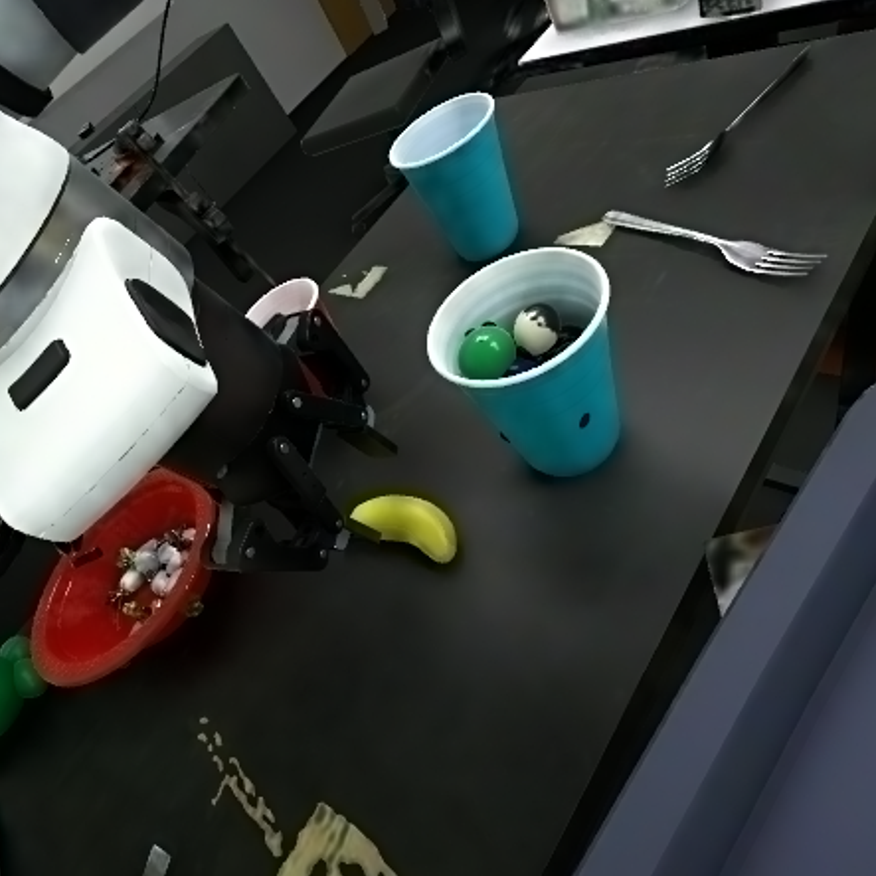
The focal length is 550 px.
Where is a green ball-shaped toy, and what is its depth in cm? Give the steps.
Position in the image: (475, 354)
Edge pixels: (459, 350), (515, 350)
Apparent span = 515 - 459 = 56 px
Physical span ≈ 3.1 cm
Depth = focal length * physical span / apparent span = 550 * 3.1 / 56 = 30.4 cm
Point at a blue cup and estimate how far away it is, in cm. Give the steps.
Position in the image: (530, 424)
Edge pixels: (513, 255), (528, 462)
Apparent span = sqrt((528 - 513)^2 + (462 - 255)^2) = 208 px
Physical span ≈ 12.1 cm
Depth = focal length * physical span / apparent span = 550 * 12.1 / 208 = 32.0 cm
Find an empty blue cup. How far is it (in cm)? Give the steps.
Position in the image: (459, 167)
Edge pixels: (429, 112), (517, 233)
Apparent span = sqrt((517 - 429)^2 + (233 - 112)^2) = 150 px
Physical span ≈ 13.2 cm
Depth = focal length * physical span / apparent span = 550 * 13.2 / 150 = 48.4 cm
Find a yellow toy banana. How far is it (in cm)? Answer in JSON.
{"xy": [408, 521], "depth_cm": 34.8}
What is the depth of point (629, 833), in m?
0.127
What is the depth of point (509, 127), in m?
0.664
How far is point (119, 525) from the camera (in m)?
0.487
